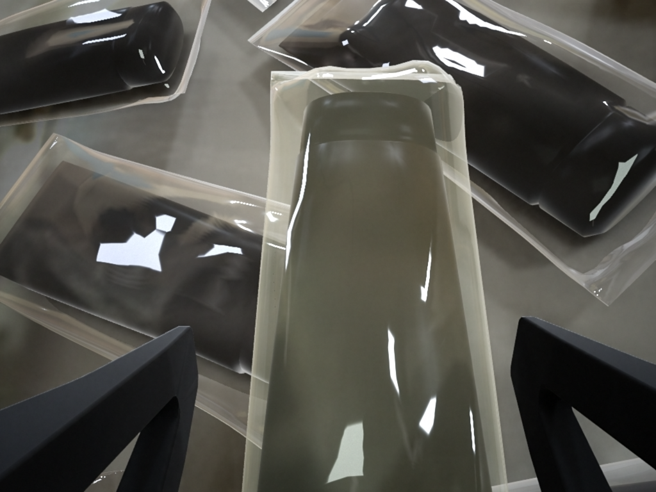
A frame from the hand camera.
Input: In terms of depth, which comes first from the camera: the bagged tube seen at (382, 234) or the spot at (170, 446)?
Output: the spot at (170, 446)
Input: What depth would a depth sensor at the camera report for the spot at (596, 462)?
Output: around 93 millimeters
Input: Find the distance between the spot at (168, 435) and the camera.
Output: around 100 millimeters
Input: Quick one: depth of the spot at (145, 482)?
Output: around 94 millimeters
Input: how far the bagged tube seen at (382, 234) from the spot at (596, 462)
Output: around 60 millimeters
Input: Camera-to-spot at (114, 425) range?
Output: around 74 millimeters
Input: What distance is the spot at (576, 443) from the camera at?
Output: around 96 millimeters
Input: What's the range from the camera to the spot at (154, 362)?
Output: around 89 millimeters
